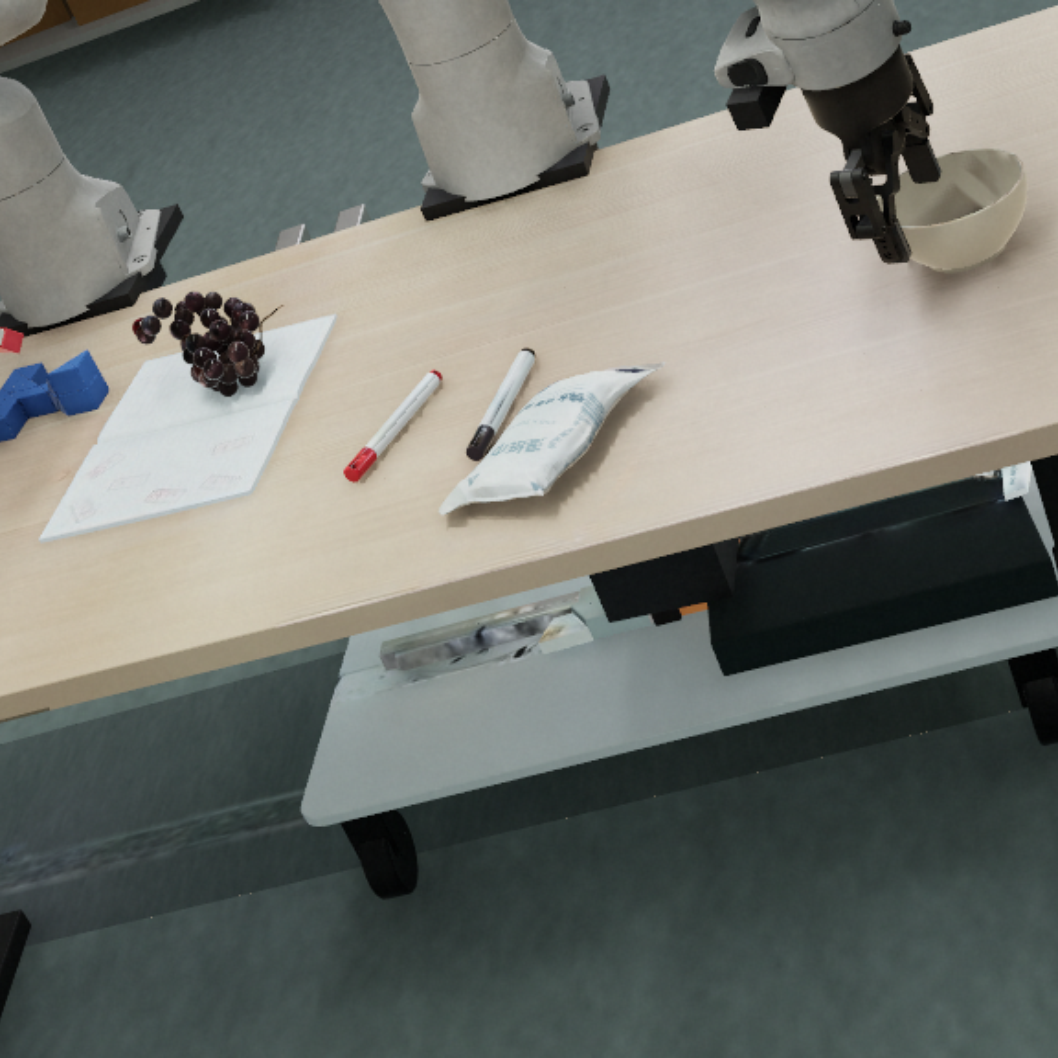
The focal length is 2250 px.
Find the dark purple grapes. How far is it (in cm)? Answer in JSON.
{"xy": [223, 379], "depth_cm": 201.6}
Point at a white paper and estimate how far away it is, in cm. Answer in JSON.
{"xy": [195, 425], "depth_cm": 201.8}
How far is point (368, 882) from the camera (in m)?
2.496
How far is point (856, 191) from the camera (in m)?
1.597
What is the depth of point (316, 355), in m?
2.045
